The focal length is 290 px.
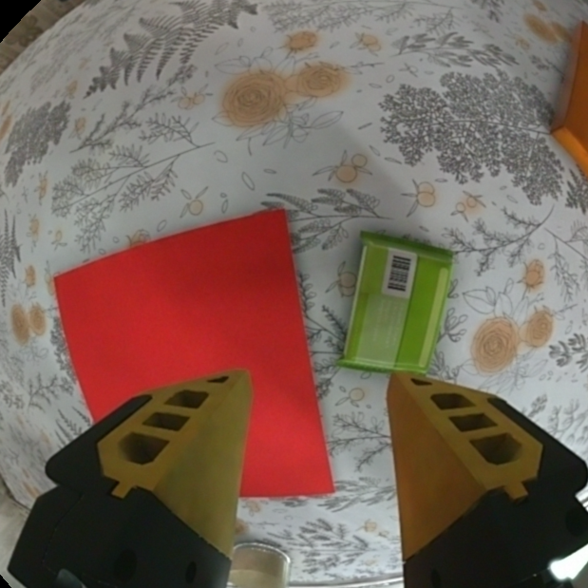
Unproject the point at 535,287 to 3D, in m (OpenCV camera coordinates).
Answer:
(0.160, -0.007, 0.143)

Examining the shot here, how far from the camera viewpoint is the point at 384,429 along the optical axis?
0.165 metres

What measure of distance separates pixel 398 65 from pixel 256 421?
0.250 metres

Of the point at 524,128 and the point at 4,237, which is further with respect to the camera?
the point at 4,237

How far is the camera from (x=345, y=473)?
172 mm

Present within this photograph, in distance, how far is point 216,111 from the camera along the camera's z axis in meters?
0.153

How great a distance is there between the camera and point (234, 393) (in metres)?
0.079

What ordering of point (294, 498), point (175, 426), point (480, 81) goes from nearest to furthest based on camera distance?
point (175, 426)
point (480, 81)
point (294, 498)

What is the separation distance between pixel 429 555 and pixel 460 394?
0.044 metres

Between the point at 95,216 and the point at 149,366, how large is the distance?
115 mm

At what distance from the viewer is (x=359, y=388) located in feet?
0.535

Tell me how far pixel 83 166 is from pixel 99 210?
0.046 metres

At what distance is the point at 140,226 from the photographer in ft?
0.545

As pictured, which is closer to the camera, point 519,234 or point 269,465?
point 519,234

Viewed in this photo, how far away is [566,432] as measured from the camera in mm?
149

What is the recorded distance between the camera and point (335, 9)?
0.134 metres

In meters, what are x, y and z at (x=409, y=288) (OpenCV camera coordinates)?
(0.058, -0.003, 0.135)
